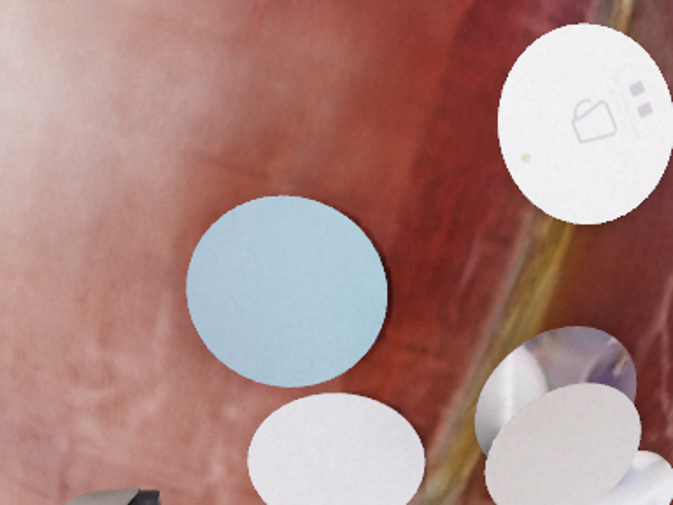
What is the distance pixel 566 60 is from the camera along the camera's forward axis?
0.401 feet

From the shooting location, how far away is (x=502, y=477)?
151 mm

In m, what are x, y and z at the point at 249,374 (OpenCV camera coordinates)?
(-0.024, 0.033, 0.145)

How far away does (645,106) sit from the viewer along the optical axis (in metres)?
0.124

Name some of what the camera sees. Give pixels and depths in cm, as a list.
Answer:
- tag (297, 456): 15.2 cm

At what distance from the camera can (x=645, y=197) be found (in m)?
0.131

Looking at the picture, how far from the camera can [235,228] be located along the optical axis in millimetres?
134

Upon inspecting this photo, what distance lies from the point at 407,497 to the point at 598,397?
2.56 inches

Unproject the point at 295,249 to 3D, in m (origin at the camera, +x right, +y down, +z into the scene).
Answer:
(-0.010, -0.001, 0.135)

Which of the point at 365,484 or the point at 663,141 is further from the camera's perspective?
the point at 365,484

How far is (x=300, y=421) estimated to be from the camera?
0.487ft

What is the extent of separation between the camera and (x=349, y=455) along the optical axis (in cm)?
15.1

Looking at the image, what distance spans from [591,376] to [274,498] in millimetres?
102

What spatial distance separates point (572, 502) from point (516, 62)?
13.7 cm

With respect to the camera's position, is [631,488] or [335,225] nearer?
[335,225]

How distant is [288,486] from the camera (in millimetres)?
155

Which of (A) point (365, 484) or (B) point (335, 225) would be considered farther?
(A) point (365, 484)

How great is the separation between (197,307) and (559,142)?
0.103m
